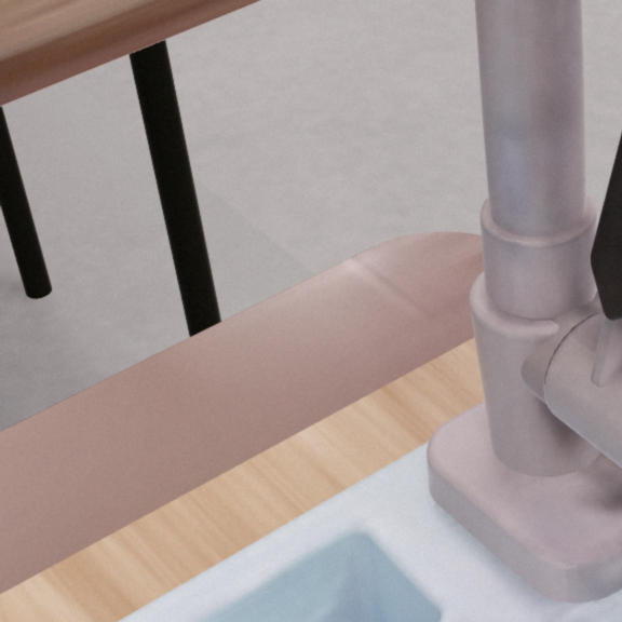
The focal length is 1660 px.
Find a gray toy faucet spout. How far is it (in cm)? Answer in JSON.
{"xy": [542, 85], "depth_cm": 28.7}
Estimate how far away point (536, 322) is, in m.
0.316
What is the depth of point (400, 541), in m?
0.344
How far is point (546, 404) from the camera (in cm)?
32.6
